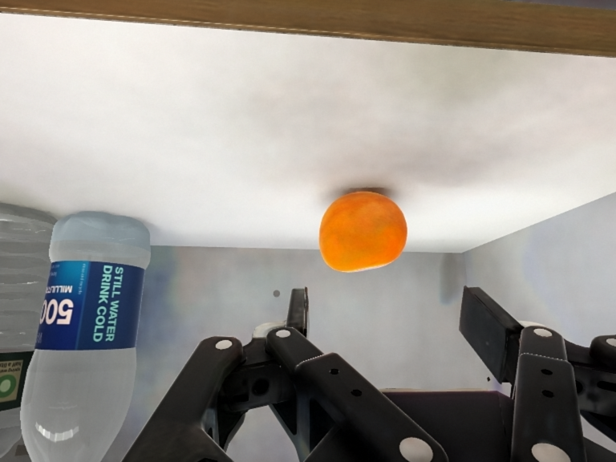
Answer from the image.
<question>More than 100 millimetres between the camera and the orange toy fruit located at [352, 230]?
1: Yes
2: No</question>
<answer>1</answer>
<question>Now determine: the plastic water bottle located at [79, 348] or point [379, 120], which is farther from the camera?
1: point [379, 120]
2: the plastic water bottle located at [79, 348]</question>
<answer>2</answer>
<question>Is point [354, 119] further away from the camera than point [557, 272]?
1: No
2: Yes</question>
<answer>1</answer>
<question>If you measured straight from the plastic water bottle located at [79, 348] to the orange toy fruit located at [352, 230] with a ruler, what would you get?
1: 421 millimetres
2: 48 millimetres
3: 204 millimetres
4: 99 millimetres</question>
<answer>3</answer>
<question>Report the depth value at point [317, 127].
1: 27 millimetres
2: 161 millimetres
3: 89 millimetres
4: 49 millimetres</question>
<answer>2</answer>
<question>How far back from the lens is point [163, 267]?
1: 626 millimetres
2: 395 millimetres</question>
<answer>2</answer>
